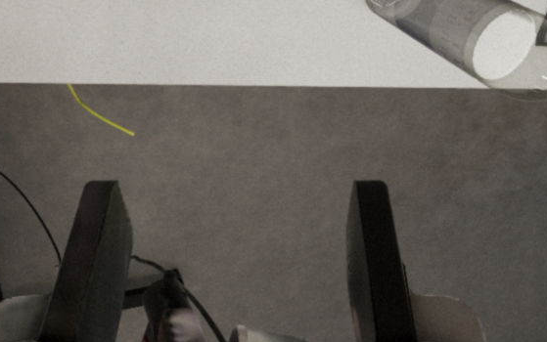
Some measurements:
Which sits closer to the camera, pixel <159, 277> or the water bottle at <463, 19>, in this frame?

water bottle at <463, 19>

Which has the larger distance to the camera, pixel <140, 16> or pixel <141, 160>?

pixel <141, 160>

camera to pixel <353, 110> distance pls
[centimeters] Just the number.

185.1

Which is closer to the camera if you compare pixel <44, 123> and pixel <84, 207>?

pixel <84, 207>

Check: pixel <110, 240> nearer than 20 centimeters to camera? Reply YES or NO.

YES.

